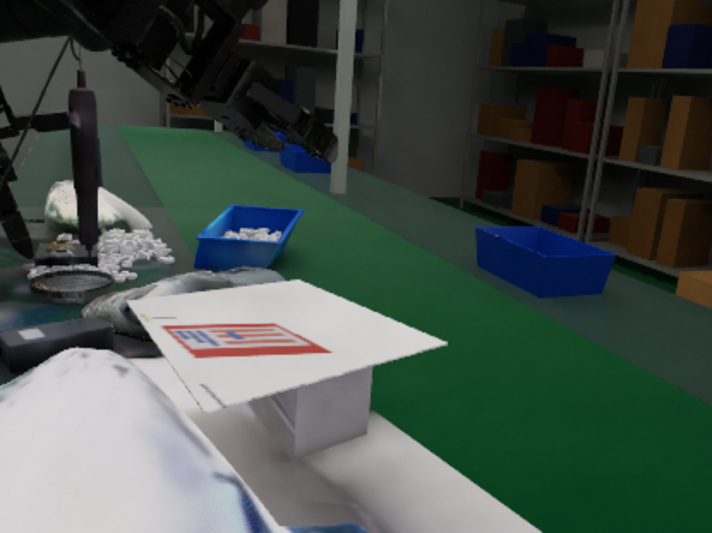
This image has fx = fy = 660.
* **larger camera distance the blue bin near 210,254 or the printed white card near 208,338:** The blue bin.
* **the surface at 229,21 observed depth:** 68 cm.
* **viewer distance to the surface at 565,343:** 94 cm.
